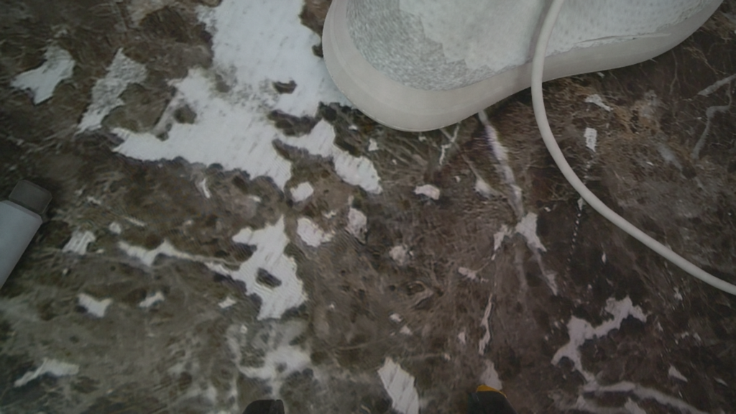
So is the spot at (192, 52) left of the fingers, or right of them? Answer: left
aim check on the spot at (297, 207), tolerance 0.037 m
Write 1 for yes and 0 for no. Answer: 0
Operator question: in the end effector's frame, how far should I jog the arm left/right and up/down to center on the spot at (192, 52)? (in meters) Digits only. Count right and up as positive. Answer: [-0.071, 0.012]
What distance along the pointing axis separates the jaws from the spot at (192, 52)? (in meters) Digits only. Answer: 0.175
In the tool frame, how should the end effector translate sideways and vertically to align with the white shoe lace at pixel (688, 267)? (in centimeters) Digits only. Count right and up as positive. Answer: [14.7, -8.0]
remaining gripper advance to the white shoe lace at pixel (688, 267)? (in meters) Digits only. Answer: 0.146
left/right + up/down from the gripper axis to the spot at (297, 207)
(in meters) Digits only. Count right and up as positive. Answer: [-0.028, -0.040]
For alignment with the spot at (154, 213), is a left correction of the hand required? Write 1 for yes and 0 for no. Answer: 1
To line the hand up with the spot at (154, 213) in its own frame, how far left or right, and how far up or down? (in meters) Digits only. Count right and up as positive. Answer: [-0.081, -0.035]
